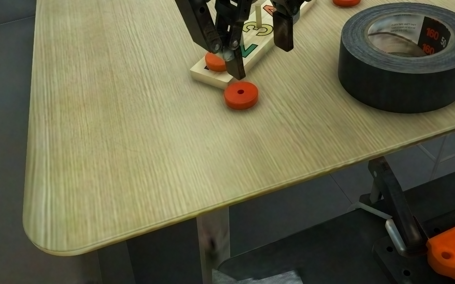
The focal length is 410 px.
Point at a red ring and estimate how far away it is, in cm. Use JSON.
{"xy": [233, 100], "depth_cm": 42.1}
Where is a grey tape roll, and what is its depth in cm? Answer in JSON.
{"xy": [406, 88], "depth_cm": 37.2}
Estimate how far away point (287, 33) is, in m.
0.388
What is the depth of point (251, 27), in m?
0.510
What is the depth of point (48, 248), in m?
0.337
